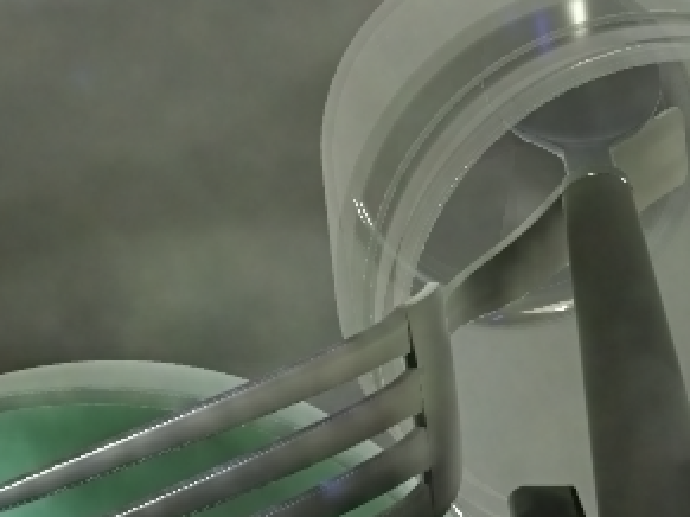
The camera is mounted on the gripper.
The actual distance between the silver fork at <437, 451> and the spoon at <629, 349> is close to forty-four millimetres.
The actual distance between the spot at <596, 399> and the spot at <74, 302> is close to one hundred forty-four millimetres.
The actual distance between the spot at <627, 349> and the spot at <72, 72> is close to one hundred forty-two millimetres.
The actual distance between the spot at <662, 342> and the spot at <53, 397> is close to ninety-one millimetres.
